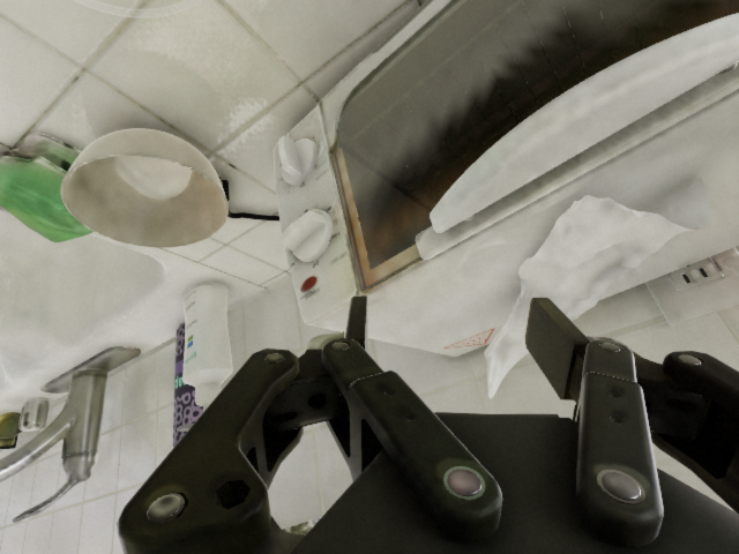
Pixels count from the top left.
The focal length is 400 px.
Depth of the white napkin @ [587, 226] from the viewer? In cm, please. 20.7 cm
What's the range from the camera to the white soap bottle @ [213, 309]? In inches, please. 22.5 in
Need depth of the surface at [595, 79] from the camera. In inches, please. 6.2 in
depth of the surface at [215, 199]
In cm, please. 39.3 cm
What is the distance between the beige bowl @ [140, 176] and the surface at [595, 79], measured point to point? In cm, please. 38.5 cm
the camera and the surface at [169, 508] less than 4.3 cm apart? nope
